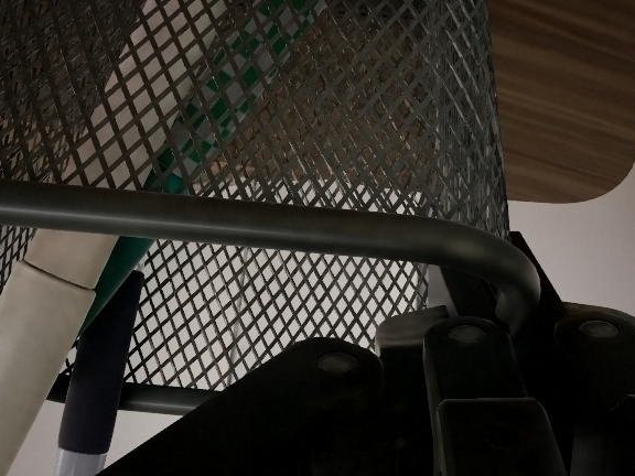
Query: How far into the scene is point <633, 364>, counting from the camera, in cm?
Result: Approx. 11.5 cm
Query: From the camera's point of view, is point <475, 157> more than 30 cm away? Yes or no?
Result: No
Query: Which one is closer up, point <0, 215> or point <253, 69>?
Result: Point <0, 215>
Query: Along the viewing direction, how far away is the mesh pen holder @ <463, 233>, in cm?
Result: Approx. 11.4 cm
Query: how far between point <452, 31> and the mesh pen holder @ <463, 233>
[cm]
Result: Approx. 8.9 cm
Query: For this photo, is point <415, 325> or point <452, 31> closer to the camera?
Result: Point <415, 325>
Query: How far are point <171, 439> and point <253, 69> from each other, in cm?
Result: Approx. 9.3 cm
Query: How far do you reckon point <0, 215> is from point <633, 364>, in cm?
Result: Approx. 8.2 cm
